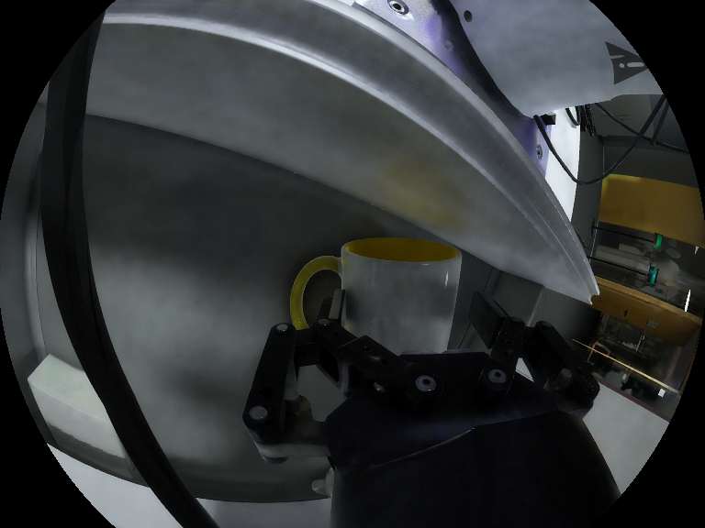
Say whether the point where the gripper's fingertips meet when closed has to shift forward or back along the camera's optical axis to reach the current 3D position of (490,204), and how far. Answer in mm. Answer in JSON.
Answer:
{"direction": "back", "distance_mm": 87}

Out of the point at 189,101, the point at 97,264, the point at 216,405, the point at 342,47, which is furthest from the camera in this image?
the point at 216,405

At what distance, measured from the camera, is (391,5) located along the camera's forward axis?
0.096 m

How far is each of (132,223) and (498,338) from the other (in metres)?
0.230

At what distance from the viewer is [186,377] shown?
0.533 ft

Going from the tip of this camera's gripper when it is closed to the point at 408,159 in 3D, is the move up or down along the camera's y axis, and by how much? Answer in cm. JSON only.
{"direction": "up", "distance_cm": 5.6}

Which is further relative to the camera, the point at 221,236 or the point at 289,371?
the point at 221,236

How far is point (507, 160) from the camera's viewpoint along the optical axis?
0.213 feet

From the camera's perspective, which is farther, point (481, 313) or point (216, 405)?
point (216, 405)

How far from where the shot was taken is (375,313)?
137 millimetres

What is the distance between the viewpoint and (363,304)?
0.462 ft

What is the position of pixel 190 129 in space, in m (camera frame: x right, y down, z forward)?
(-0.095, -0.079, 0.106)

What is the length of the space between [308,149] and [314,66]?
0.064 meters

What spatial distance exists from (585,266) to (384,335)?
0.155 meters

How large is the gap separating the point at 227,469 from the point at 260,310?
23.9 centimetres

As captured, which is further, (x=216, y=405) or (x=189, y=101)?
(x=216, y=405)

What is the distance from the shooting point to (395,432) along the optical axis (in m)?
0.058

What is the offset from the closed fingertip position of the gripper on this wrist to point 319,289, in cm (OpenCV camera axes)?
(-6.4, -0.2, 2.5)

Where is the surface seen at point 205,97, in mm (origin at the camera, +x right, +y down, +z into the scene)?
(-51, -58, 60)

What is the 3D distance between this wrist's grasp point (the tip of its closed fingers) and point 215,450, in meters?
0.270

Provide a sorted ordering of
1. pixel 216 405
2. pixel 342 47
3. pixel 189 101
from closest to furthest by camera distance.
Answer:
pixel 342 47 < pixel 189 101 < pixel 216 405

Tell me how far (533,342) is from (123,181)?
0.278m

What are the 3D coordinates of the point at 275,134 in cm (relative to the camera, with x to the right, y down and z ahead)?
(-3.2, -5.4, 8.8)

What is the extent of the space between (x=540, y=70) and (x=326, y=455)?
9.50 inches

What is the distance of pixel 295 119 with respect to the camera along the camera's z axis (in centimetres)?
6.8

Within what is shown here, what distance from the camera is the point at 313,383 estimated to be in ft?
0.696

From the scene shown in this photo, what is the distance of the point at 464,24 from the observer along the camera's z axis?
0.102 meters
